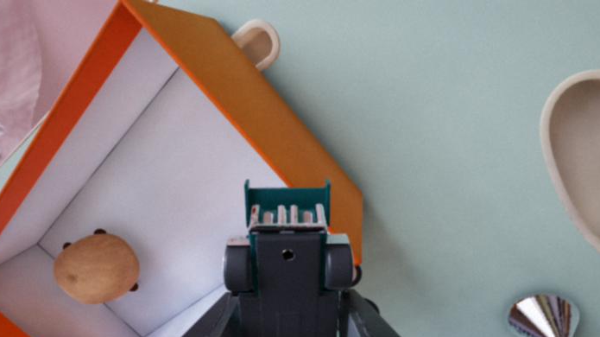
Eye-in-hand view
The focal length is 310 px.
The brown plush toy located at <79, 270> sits 21.2 centimetres from the camera.
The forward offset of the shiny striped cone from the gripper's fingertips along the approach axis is 5.5 centimetres.
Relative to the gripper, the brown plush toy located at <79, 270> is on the left.
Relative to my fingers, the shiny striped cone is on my right.
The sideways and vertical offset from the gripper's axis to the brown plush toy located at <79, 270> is 14.6 centimetres left and 6.7 centimetres down.
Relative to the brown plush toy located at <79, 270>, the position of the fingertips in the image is lower.
